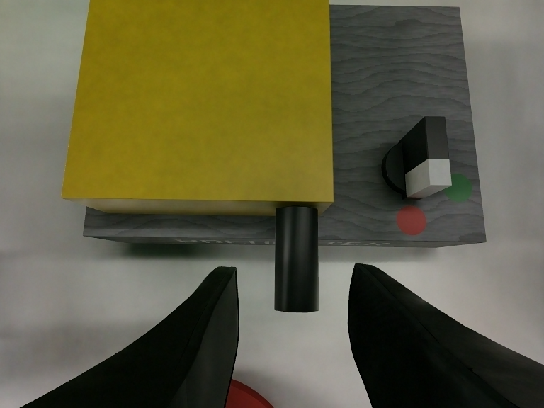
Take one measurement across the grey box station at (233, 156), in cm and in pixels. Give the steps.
Actual size ≈ 16.7 cm
Edge pixels: (66, 156), (476, 156)
Size in pixels = 476 − 66 = 410 px
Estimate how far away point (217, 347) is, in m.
0.070
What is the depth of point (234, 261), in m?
0.175
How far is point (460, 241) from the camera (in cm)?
13.6
